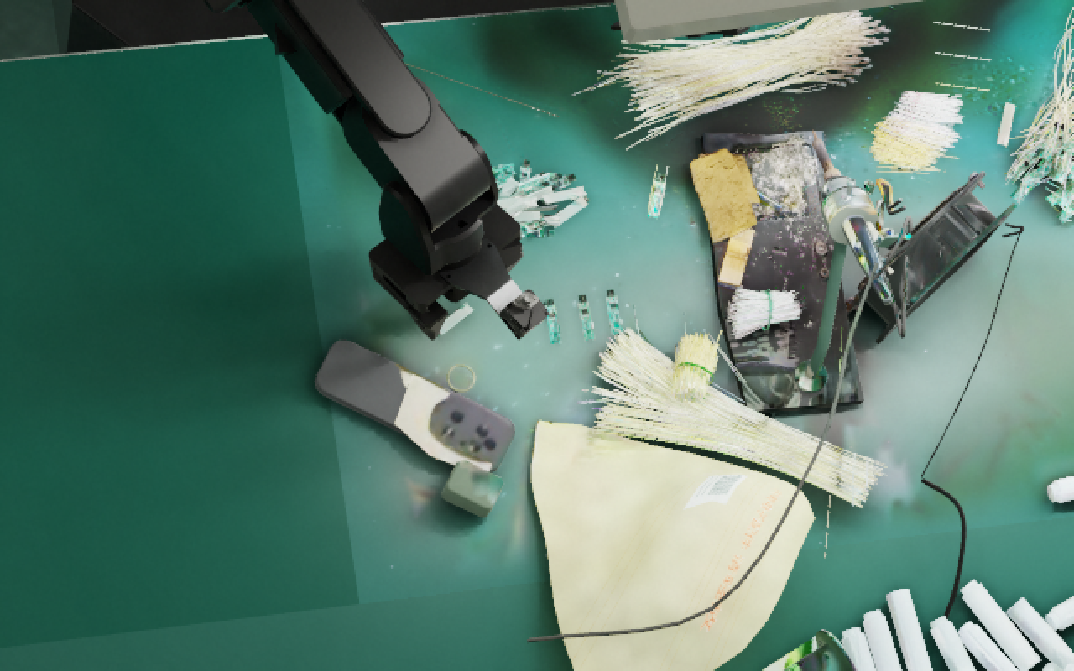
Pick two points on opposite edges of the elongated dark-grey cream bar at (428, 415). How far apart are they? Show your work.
Physical size: about 15.8 cm
Endpoints: (322, 363), (505, 454)
Apparent size = sqrt((505 - 322)^2 + (454 - 363)^2) = 204 px
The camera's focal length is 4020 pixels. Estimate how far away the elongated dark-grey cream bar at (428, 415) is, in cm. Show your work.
Distance = focal length * physical size / apparent size = 4020 * 15.8 / 204 = 311.4 cm
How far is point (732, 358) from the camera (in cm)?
315.8
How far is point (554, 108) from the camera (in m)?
3.202
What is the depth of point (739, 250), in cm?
317.6
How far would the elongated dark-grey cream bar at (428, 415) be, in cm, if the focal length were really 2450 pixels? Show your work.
Distance = focal length * physical size / apparent size = 2450 * 15.8 / 204 = 189.8 cm
